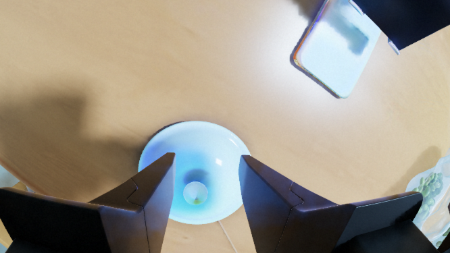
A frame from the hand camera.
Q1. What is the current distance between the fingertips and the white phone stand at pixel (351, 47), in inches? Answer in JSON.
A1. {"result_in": 6.8}

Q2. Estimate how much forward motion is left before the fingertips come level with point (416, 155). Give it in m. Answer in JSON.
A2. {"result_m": 0.076}

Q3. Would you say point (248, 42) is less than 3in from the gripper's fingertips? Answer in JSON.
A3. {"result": false}

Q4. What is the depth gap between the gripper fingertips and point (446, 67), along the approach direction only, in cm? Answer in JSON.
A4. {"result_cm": 9.2}

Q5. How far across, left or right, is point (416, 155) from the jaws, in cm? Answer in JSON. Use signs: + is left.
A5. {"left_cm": -28.3}

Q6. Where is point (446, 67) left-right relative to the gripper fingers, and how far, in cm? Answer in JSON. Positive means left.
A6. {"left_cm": -34.1}

